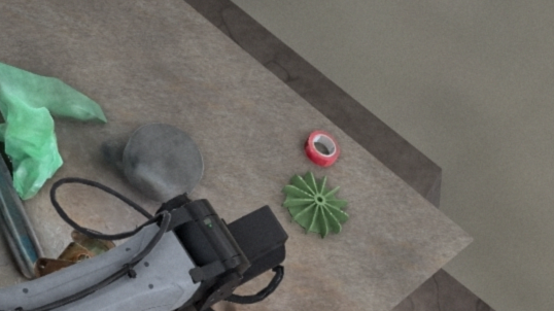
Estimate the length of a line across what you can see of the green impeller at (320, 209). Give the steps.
True size ~ 9.7 cm
Edges: (290, 185), (340, 225)
Apparent size = sqrt((340 - 290)**2 + (225 - 185)**2) = 64 px
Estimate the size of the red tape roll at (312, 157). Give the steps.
True size ~ 5.5 cm
Edges: (307, 138), (335, 158)
Apparent size = sqrt((335 - 307)**2 + (158 - 138)**2) = 34 px
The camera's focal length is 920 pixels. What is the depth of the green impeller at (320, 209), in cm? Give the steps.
Distance from the camera = focal length * true size / apparent size = 920 * 9.7 / 64 = 139.4 cm
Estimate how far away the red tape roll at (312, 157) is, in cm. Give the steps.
Distance from the camera = focal length * true size / apparent size = 920 * 5.5 / 34 = 148.8 cm
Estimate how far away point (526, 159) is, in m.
2.407
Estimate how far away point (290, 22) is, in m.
2.476
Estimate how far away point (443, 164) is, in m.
2.551
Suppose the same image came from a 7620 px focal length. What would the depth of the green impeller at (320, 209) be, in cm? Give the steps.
Distance from the camera = focal length * true size / apparent size = 7620 * 9.7 / 64 = 1154.9 cm
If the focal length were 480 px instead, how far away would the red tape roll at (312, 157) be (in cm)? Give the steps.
Distance from the camera = focal length * true size / apparent size = 480 * 5.5 / 34 = 77.6 cm
